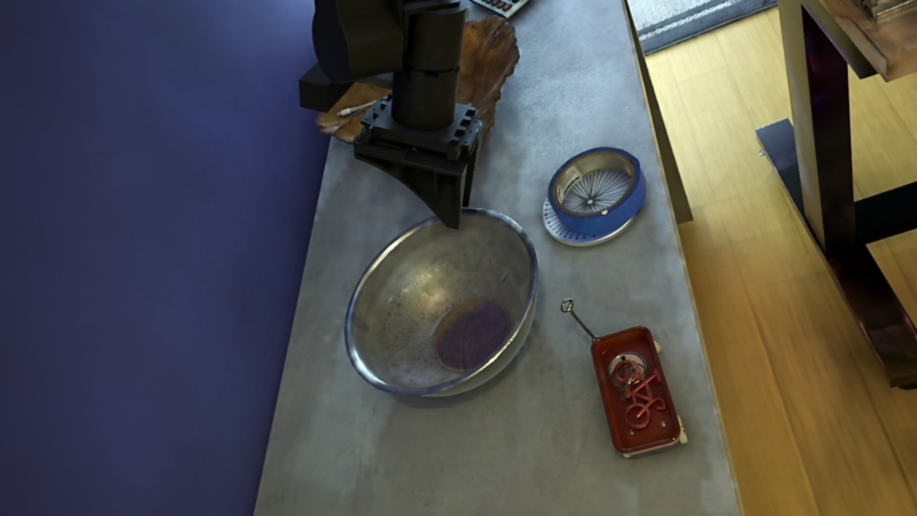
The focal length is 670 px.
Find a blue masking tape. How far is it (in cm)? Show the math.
Location: (592, 165)
Endpoints: (555, 212), (641, 168)
Size in pixels = √((641 - 555)² + (212 - 168)²) = 97 px
Real size ≈ 9.2 cm
Distance = focal length · real size / size in pixels = 670 · 9.2 / 97 = 63.5 cm
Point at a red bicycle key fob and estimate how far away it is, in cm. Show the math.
Location: (628, 378)
Endpoints: (633, 361), (648, 425)
Size in pixels = √((648 - 633)² + (425 - 361)²) = 66 px
Real size ≈ 5.3 cm
Distance = focal length · real size / size in pixels = 670 · 5.3 / 66 = 53.8 cm
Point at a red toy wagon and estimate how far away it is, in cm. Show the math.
Location: (630, 440)
Endpoints: (598, 381), (659, 358)
Size in pixels = √((659 - 598)² + (381 - 358)²) = 65 px
Real size ≈ 5.0 cm
Distance = focal length · real size / size in pixels = 670 · 5.0 / 65 = 51.5 cm
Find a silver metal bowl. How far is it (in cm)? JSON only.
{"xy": [423, 316], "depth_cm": 69.2}
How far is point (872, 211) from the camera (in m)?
1.233
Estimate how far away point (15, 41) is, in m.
0.567
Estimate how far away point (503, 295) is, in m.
0.667
